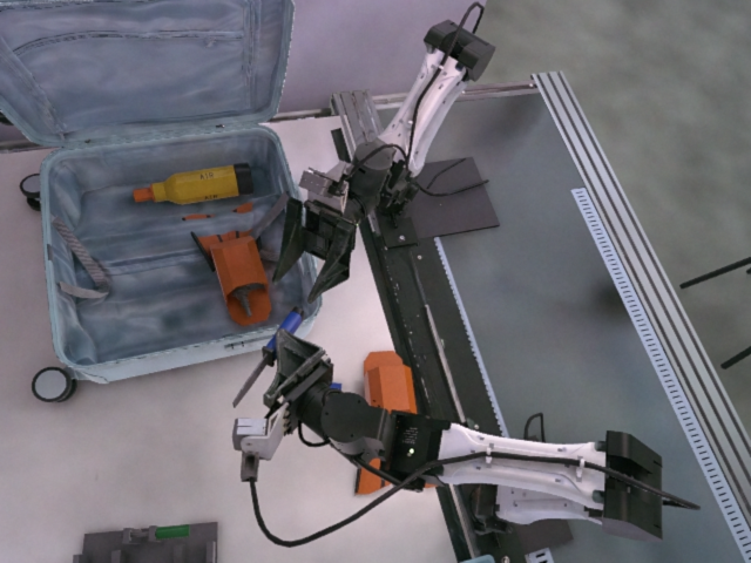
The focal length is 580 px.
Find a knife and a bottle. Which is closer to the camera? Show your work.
Knife: pixel (269, 353), depth ≈ 78.3 cm
Bottle: pixel (175, 190), depth ≈ 108.1 cm
Comparison: 78.3 < 108.1
Answer: knife
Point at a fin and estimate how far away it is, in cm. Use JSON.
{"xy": [224, 256], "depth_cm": 102.0}
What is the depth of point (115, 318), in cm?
101.3
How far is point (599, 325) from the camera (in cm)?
118.9
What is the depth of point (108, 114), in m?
1.002
